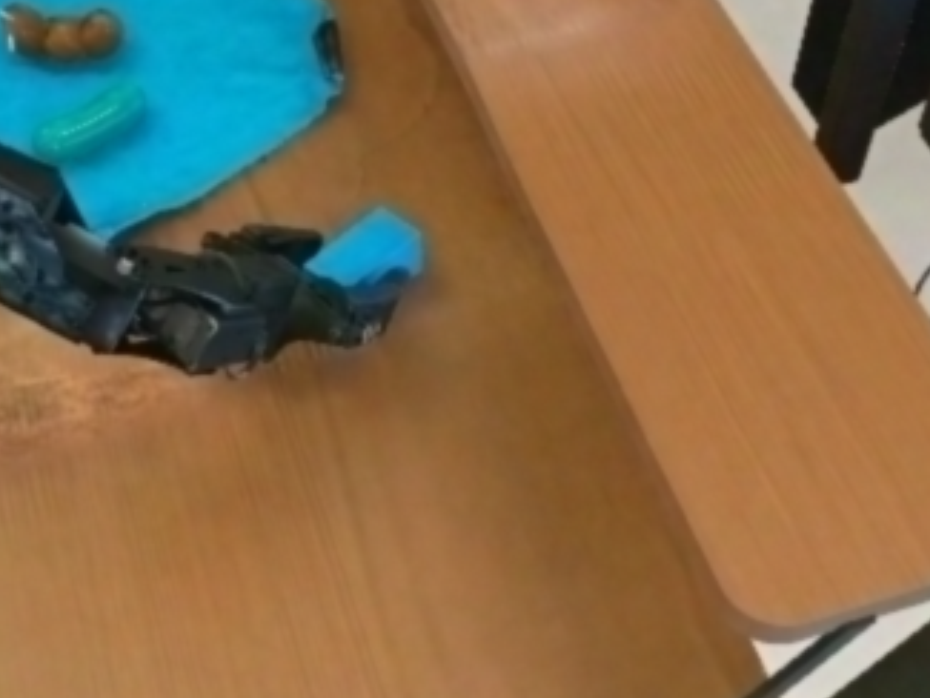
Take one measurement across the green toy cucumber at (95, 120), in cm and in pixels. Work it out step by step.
True size: about 7.3 cm
Edges: (34, 152), (145, 96)
Size in pixels = sqrt((145 - 34)^2 + (152 - 96)^2) = 124 px
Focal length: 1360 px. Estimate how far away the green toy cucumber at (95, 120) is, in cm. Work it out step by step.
Depth = focal length * true size / size in pixels = 1360 * 7.3 / 124 = 80.1 cm
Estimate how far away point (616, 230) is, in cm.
61.0
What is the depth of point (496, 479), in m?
0.691
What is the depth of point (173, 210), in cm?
77.8
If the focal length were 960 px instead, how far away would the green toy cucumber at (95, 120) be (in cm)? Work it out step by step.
Depth = focal length * true size / size in pixels = 960 * 7.3 / 124 = 56.5 cm
